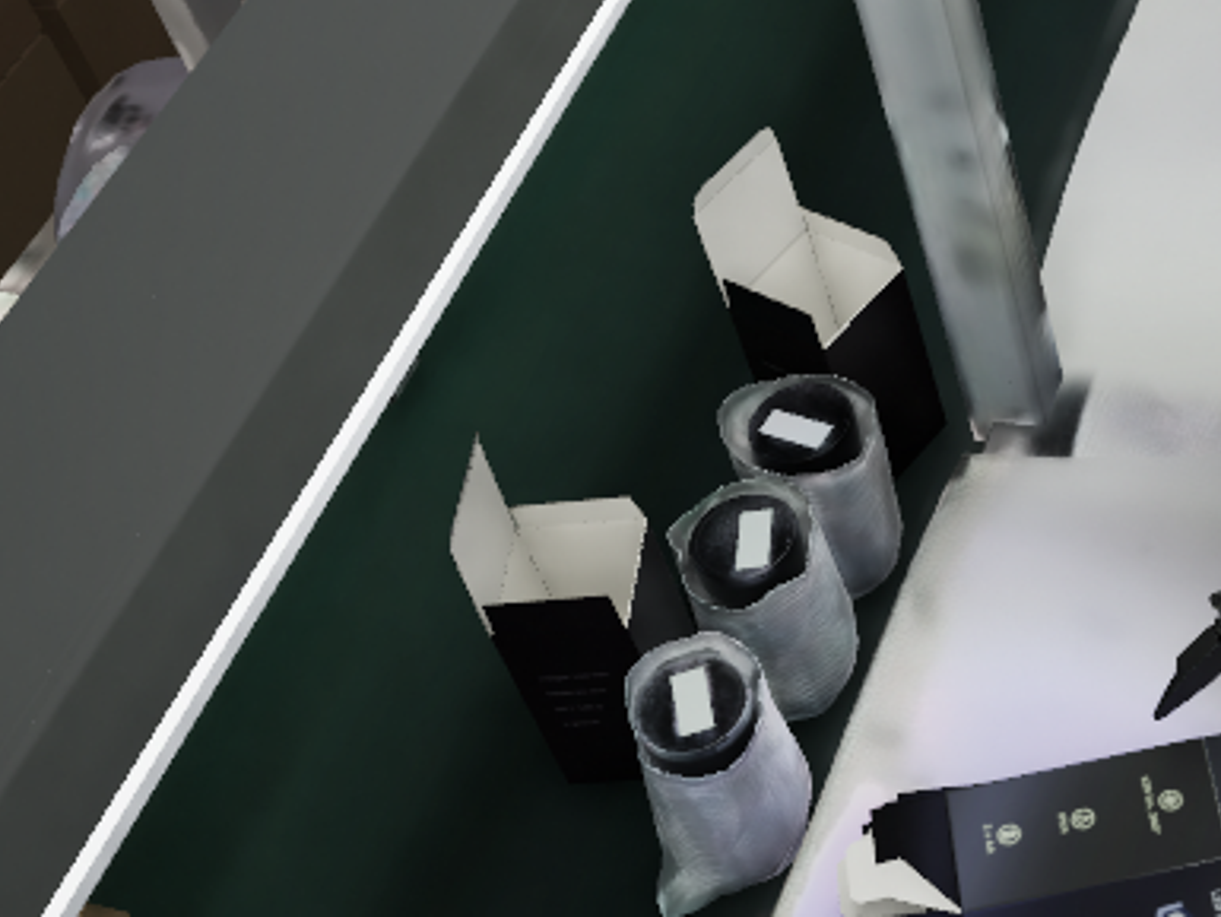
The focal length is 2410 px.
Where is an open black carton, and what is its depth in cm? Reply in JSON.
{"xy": [607, 617], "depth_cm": 127.2}
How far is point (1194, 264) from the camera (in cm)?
156.3
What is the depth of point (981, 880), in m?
1.228
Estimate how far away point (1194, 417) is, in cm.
147.0
